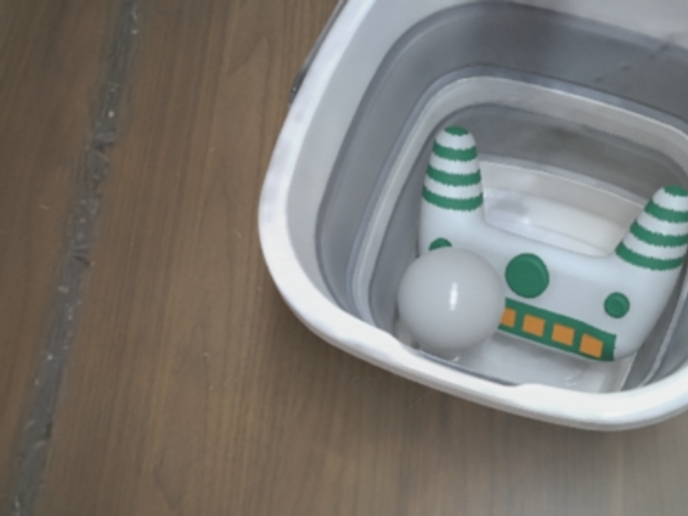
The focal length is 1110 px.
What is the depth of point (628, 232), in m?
0.61
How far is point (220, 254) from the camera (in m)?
0.72
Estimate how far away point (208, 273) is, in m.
0.72
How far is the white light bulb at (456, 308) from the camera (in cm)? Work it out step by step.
True span ≈ 5.9 cm
Edge pixels: (421, 255), (481, 345)
Apparent span = √((481 − 421)² + (345 − 255)²) = 108 px
Distance = focal length × true span ÷ apparent span = 1110 × 5.9 ÷ 108 = 60.6 cm
